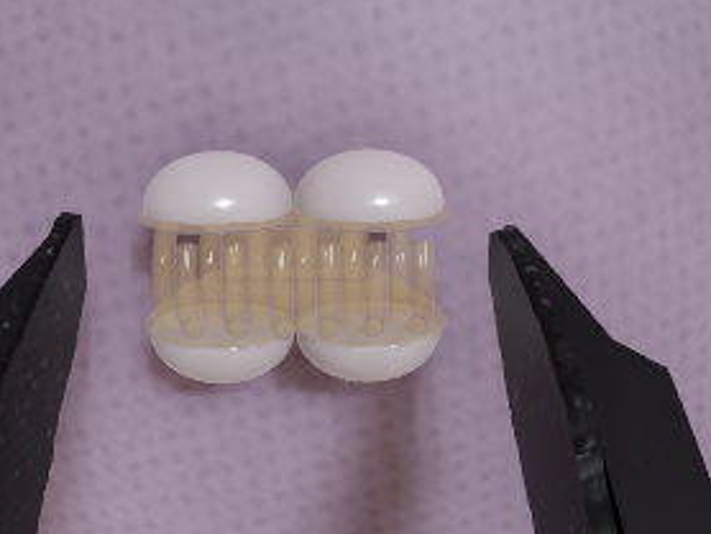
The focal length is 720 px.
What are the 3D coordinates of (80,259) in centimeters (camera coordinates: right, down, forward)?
(-3.9, 0.0, 9.7)

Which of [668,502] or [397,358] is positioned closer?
[668,502]

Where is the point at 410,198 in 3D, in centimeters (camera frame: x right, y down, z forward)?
(0.8, -1.0, 10.0)

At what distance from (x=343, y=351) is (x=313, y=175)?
0.026 m

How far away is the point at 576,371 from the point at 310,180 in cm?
4.8

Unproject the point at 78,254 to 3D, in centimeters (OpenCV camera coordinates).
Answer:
(-3.9, -0.1, 9.5)

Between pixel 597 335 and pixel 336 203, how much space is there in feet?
0.131

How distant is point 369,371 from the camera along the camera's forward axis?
0.105 meters

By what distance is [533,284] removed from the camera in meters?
0.088

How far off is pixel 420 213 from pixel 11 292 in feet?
0.184

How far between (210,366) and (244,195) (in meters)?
0.026

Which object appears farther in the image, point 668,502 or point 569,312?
point 569,312

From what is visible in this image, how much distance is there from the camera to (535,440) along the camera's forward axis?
0.271 ft

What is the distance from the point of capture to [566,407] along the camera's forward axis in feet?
0.238

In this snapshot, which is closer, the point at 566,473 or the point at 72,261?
the point at 566,473

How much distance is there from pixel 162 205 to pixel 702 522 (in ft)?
0.258

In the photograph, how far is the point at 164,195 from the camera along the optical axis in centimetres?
9.8

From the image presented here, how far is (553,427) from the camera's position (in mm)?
76

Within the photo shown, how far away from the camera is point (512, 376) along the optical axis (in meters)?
0.093

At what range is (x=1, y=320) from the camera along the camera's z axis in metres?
0.078

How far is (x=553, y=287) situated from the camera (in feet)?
0.293
